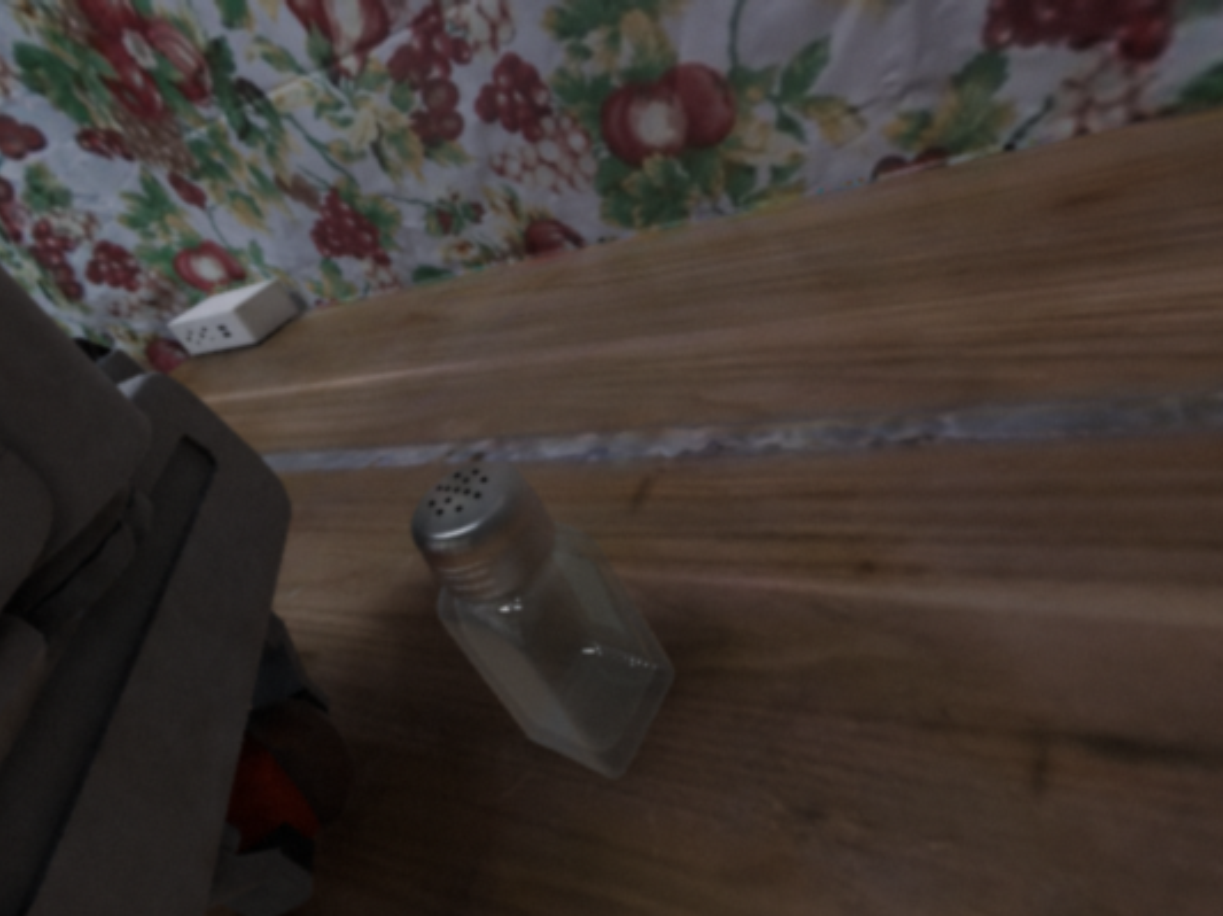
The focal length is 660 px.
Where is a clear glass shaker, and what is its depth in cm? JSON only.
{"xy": [588, 701], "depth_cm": 17.8}
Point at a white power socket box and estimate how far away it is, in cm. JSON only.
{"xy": [223, 324], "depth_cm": 72.4}
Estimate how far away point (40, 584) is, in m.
0.13
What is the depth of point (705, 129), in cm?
46.9
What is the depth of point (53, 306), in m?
0.83
